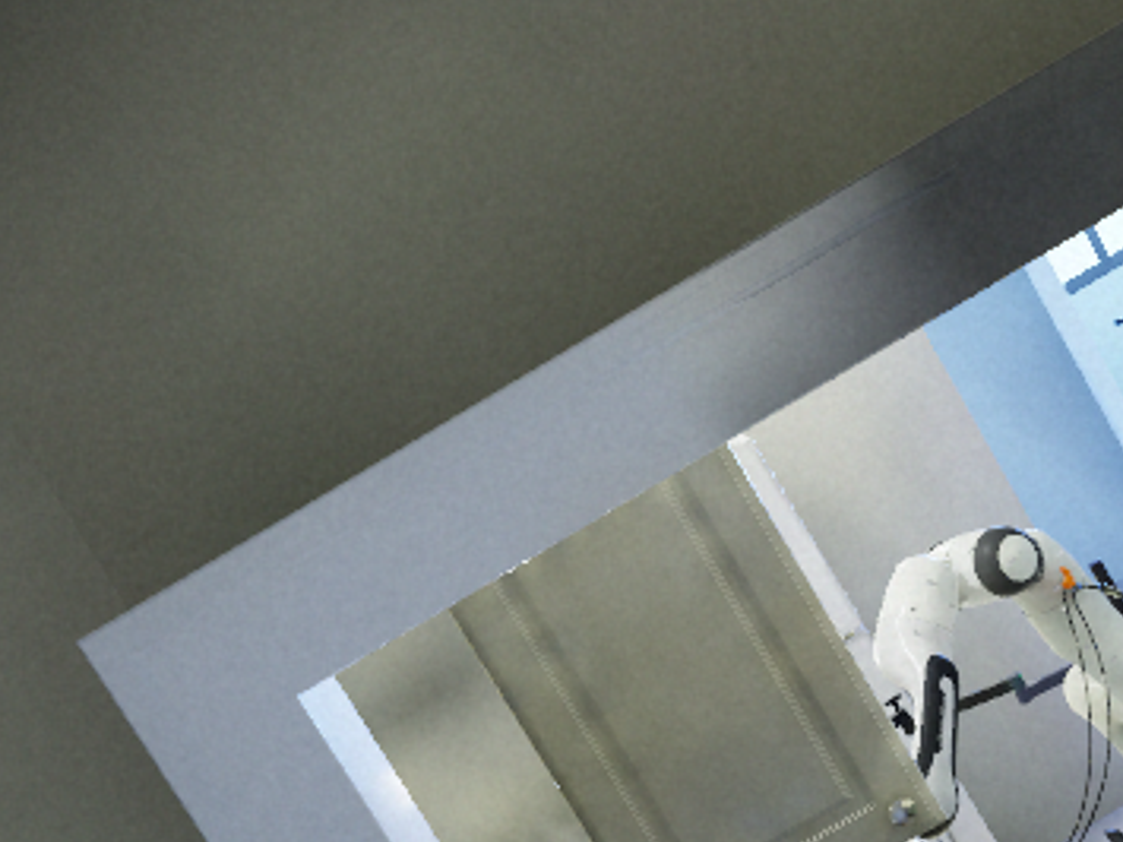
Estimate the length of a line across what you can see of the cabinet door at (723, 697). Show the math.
Physical size ≈ 37.5 cm
Endpoints: (563, 792), (837, 630)
Apparent size = √((837 - 563)² + (792 - 630)²) = 318 px
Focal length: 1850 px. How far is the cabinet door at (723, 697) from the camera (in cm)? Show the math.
Distance from the camera = focal length · physical size / apparent size = 1850 · 37.5 / 318 = 218.2 cm
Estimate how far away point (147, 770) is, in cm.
101.2
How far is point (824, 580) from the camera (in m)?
4.47
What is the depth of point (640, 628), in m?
2.16
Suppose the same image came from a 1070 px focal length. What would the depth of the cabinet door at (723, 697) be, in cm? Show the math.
Distance from the camera = focal length · physical size / apparent size = 1070 · 37.5 / 318 = 126.2 cm
